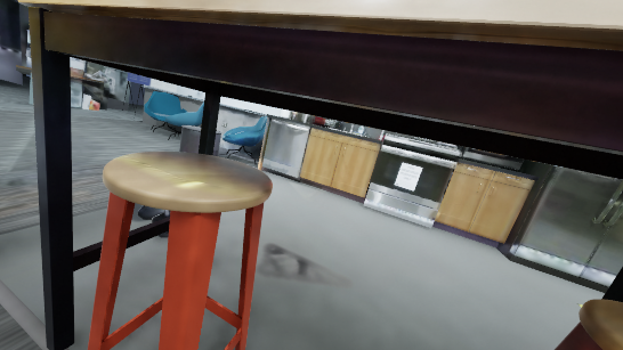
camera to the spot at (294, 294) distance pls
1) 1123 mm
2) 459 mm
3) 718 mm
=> 1
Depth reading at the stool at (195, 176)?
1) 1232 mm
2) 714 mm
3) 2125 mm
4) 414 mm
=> 4
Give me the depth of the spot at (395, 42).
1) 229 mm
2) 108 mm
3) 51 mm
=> 1
